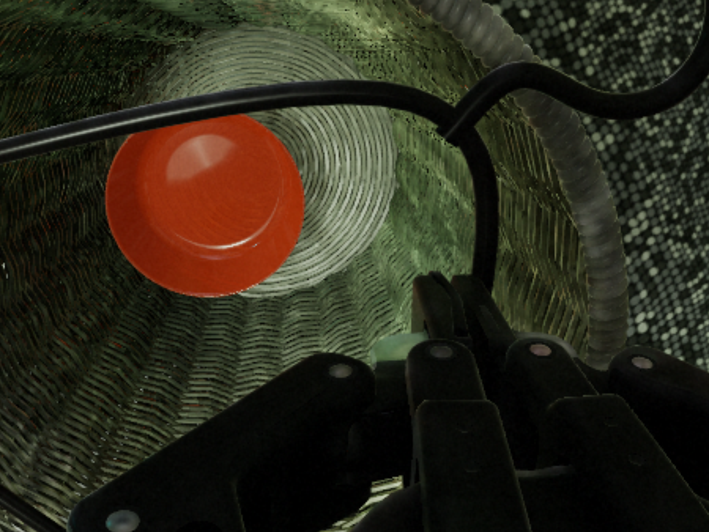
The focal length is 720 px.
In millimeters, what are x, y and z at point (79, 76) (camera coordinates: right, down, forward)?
(-132, -95, 324)

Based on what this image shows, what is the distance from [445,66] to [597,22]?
0.997 feet

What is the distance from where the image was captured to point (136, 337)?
0.395 m

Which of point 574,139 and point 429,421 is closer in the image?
point 429,421

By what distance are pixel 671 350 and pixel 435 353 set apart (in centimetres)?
51.1

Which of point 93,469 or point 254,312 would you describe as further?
point 254,312

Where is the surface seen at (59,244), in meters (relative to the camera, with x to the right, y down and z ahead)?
(-0.159, -0.014, 0.365)

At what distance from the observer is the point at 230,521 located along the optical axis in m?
0.081

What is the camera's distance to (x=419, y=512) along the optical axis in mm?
87

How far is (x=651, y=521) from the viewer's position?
0.075 metres

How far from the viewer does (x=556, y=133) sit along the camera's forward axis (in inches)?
7.23

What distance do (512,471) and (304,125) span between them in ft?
1.239

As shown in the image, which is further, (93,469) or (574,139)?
(93,469)

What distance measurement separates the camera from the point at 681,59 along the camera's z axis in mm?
494

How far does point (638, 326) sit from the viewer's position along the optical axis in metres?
0.548

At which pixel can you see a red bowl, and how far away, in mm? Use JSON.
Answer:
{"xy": [163, 188], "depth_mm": 447}

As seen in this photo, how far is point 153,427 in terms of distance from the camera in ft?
1.154

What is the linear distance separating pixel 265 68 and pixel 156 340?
17.7 cm
